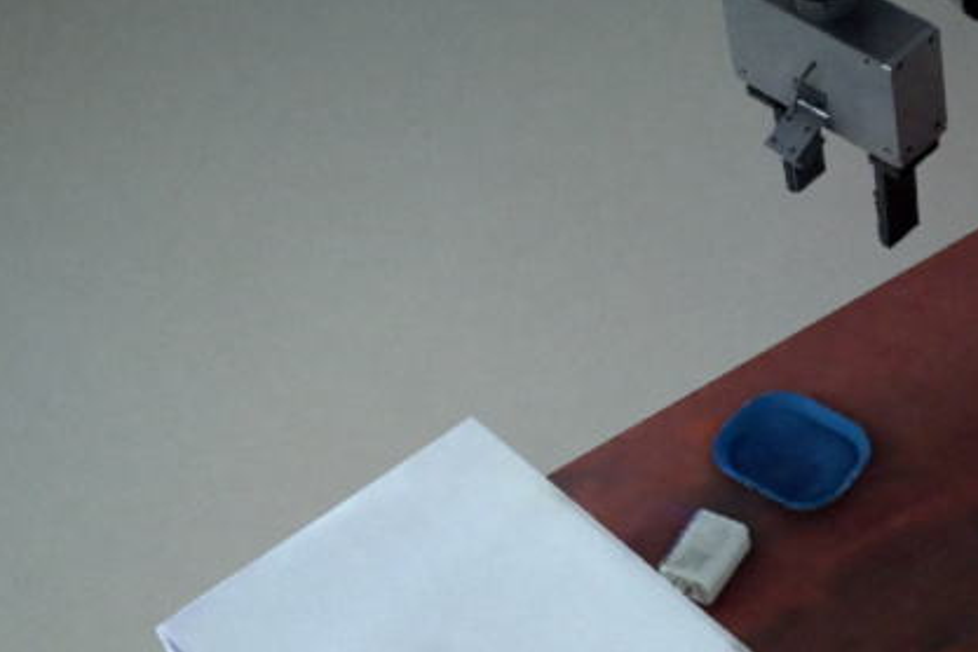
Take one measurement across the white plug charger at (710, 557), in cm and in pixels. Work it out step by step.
Actual span ≈ 4.0 cm
Edge pixels: (680, 537), (731, 572)
Apparent span = √((731 - 680)² + (572 - 537)²) = 62 px
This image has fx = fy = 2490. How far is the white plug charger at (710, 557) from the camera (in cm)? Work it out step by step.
Distance from the camera = focal length · actual span / apparent span = 2490 · 4.0 / 62 = 160.6 cm
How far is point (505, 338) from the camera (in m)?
2.815
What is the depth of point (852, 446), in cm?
167.5
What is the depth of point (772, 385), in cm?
172.4
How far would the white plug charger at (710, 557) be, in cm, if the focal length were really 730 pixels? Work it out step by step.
Distance from the camera = focal length · actual span / apparent span = 730 · 4.0 / 62 = 47.1 cm
